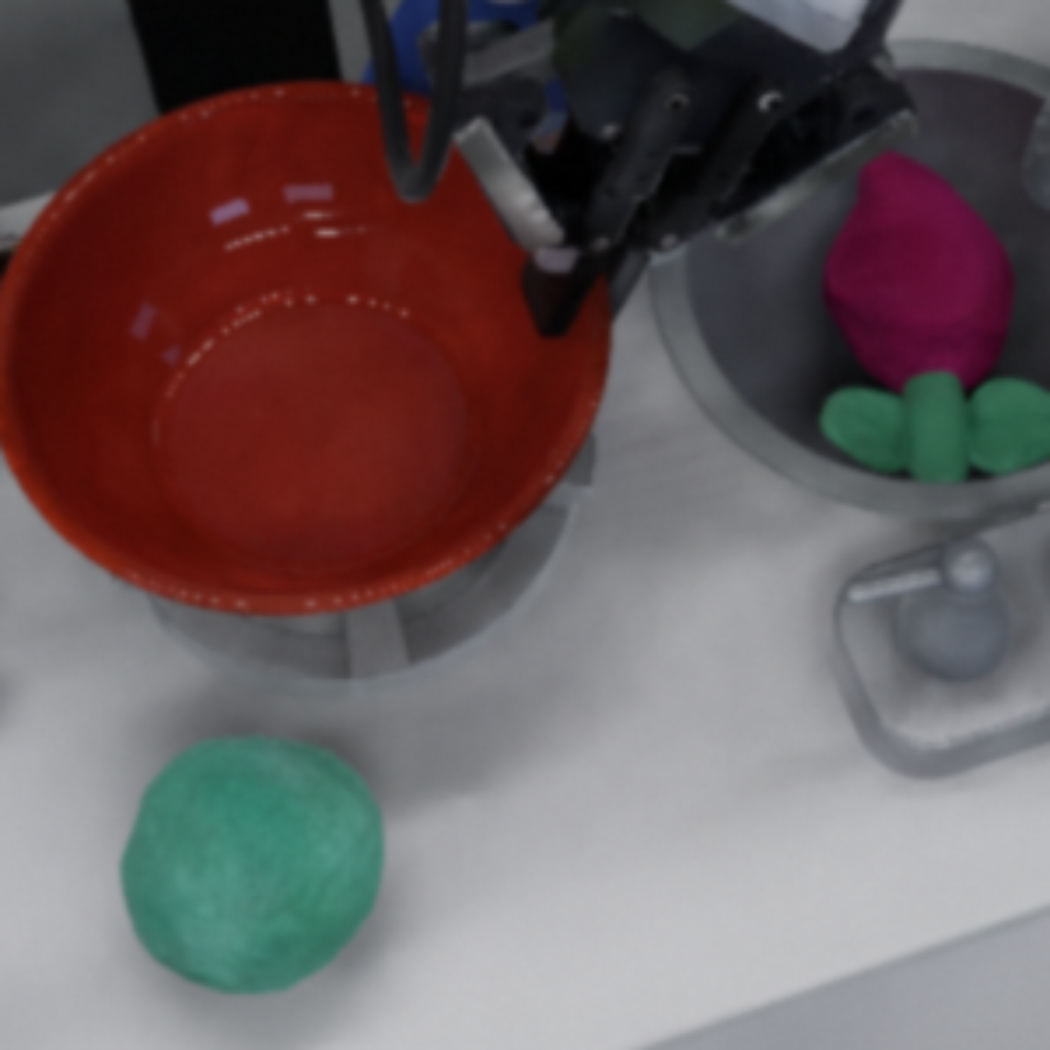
1. How wide must the gripper open to fit around the green ball at x=264, y=834? Roughly is fine.
6 cm
2. Which is closest to the camera between the toy tap knob at x=960, y=621 and the beetroot plushy at x=911, y=281?
the toy tap knob
